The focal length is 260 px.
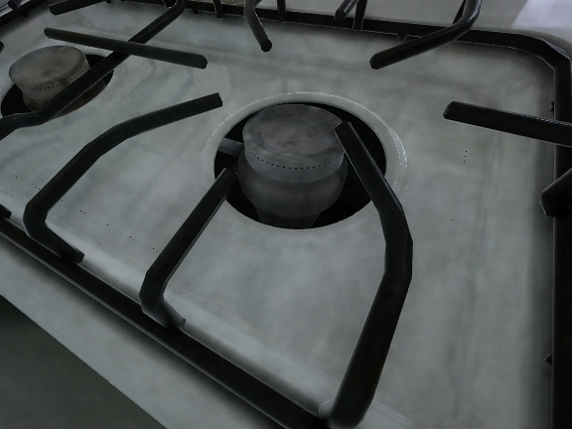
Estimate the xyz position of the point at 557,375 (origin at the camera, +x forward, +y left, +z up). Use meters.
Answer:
(0.084, -0.075, -0.045)

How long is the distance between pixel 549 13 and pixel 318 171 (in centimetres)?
18.1

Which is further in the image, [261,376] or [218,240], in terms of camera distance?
[218,240]

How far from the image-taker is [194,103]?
106mm

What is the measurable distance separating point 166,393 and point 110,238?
0.300ft

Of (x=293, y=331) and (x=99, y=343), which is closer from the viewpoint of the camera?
(x=99, y=343)

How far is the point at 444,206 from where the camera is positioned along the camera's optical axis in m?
0.142

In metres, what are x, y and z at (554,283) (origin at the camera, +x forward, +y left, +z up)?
(0.098, -0.087, -0.023)

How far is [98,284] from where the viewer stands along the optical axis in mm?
93

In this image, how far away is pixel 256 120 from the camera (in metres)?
0.156

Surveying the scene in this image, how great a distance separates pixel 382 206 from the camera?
0.080 metres

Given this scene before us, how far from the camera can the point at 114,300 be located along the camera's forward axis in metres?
0.089

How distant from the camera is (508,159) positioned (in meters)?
0.147

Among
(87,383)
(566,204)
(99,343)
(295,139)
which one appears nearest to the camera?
(99,343)

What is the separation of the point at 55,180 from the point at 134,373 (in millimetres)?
74

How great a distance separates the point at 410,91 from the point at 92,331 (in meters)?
0.222

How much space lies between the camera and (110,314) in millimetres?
91
